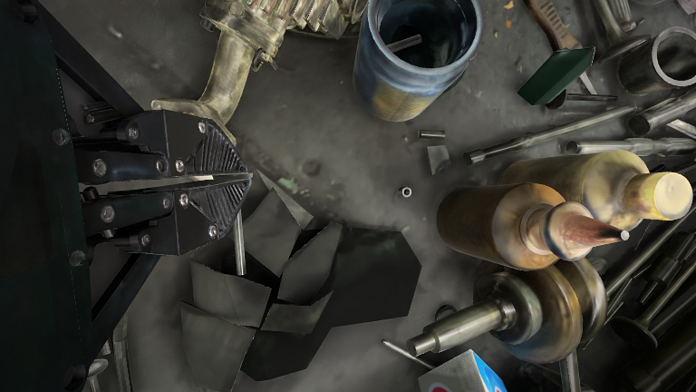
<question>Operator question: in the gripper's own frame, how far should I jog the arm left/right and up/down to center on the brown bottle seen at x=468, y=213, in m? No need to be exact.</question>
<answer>Right 0.15 m, down 0.03 m</answer>
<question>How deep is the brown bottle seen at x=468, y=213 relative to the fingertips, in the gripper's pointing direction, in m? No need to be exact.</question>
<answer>0.06 m</answer>
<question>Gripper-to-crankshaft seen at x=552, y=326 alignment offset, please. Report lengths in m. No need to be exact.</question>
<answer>Right 0.21 m, down 0.11 m</answer>
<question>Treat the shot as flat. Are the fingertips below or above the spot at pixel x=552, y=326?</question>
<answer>Above</answer>
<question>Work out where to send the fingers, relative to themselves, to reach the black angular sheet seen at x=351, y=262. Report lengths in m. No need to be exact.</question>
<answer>Right 0.06 m, down 0.07 m, forward 0.08 m</answer>
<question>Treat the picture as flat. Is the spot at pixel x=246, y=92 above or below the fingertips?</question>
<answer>Above</answer>
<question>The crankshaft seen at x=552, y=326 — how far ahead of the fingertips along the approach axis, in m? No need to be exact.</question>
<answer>0.06 m</answer>
